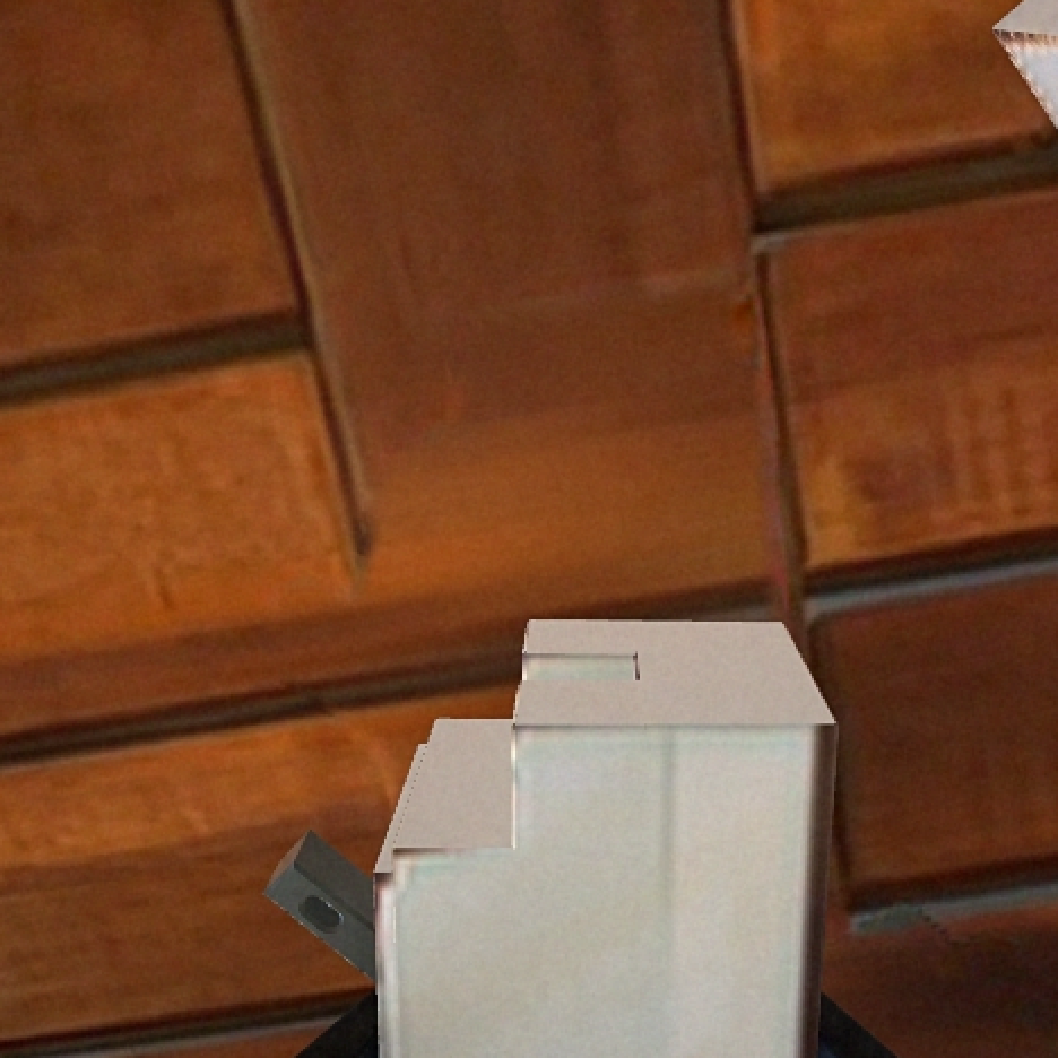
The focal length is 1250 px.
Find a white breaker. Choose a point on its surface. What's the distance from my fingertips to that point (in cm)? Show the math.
Where the fingertips would meet: pixel (596, 1026), depth ≈ 15.7 cm
White breaker: pixel (661, 1009), depth ≈ 13.3 cm
Forward = object depth - fingertip depth = 13.3 - 15.7 = -2.4 cm
Right of the fingertips ≈ 0.7 cm
Down from the fingertips ≈ -1.2 cm
Straight-line distance = √(forward² + right² + down²) = √((-2.4)² + 0.7² + (-1.2)²) = 2.8 cm
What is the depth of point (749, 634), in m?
0.152
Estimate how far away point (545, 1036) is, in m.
0.134
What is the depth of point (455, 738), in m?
0.154
